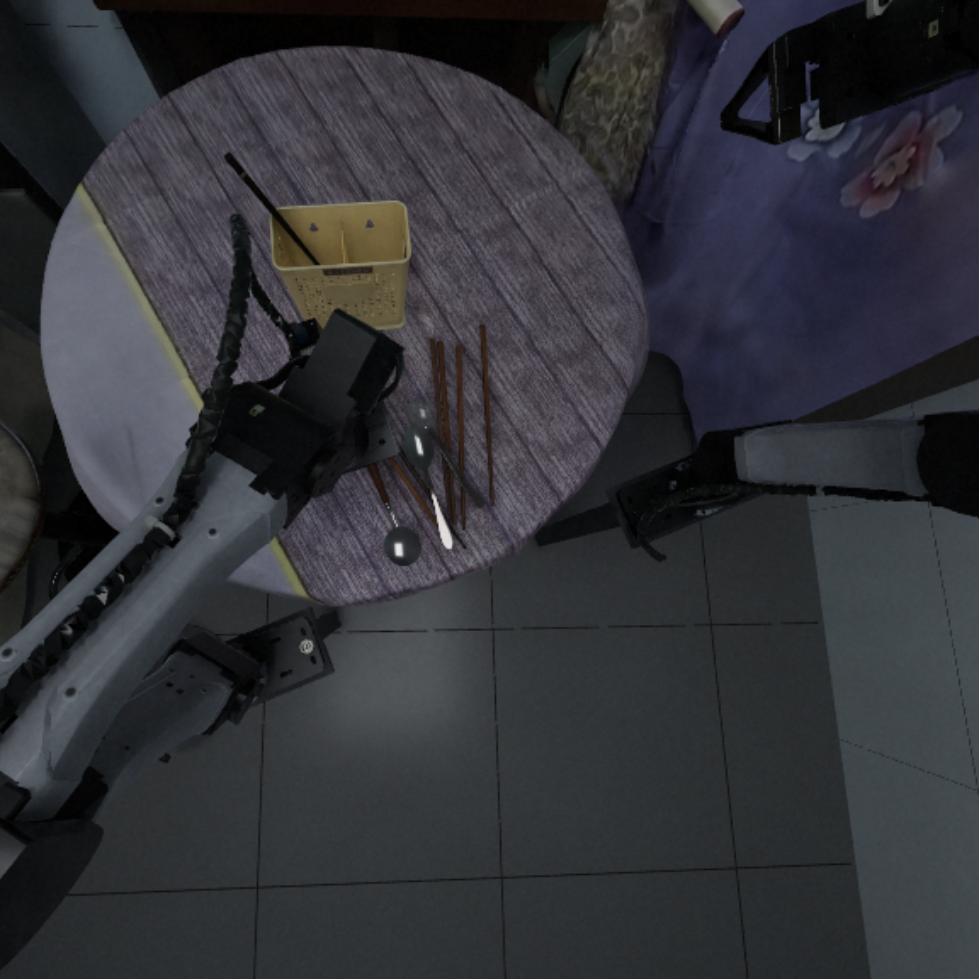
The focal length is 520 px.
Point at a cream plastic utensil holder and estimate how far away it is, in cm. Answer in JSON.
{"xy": [361, 254], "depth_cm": 64.7}
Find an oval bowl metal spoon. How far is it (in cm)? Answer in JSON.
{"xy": [418, 451], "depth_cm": 68.4}
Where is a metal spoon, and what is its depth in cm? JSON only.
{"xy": [410, 544], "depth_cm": 61.3}
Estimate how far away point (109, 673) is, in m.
0.234
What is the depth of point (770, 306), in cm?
109.0
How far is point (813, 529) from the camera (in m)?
1.480
